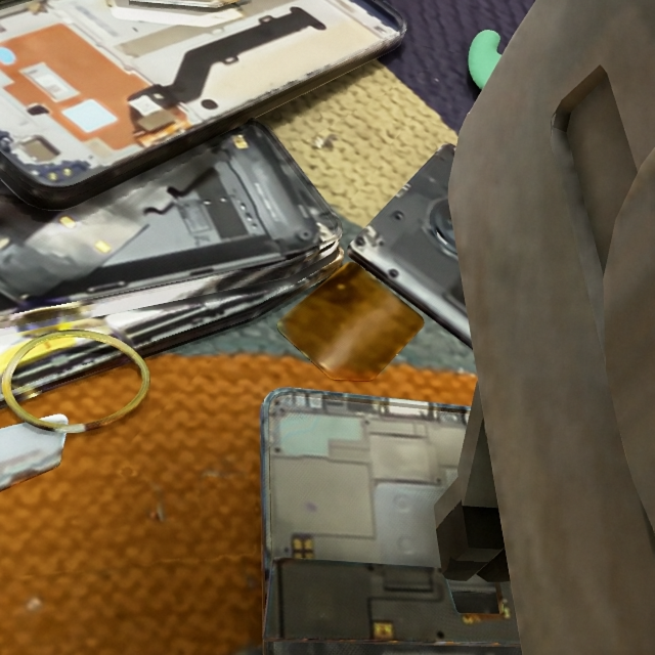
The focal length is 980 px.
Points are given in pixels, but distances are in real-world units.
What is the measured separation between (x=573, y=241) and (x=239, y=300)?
13.7cm

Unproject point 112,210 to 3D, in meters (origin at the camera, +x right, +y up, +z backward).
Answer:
(-0.057, 0.031, -0.258)

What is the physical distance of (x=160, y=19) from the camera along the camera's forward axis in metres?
0.300

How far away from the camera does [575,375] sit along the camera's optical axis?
5.10 inches

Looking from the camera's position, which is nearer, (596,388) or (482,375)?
(596,388)

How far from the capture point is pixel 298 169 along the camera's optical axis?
0.928 feet

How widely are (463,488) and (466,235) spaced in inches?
1.91

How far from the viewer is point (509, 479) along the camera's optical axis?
145 mm

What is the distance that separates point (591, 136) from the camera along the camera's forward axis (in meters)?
0.137

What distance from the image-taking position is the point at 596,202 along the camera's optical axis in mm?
134

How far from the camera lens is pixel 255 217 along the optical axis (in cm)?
26.9

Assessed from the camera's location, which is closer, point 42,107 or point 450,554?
point 450,554

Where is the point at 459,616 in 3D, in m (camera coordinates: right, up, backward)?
(0.030, -0.066, -0.222)

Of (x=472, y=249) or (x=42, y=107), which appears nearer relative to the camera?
(x=472, y=249)

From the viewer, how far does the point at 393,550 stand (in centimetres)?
23.1

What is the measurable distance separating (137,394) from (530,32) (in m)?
0.128

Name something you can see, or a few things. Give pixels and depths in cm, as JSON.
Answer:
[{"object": "yellow rubber band", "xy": [5, 390], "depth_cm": 22.3}]

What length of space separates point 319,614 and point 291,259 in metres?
0.094
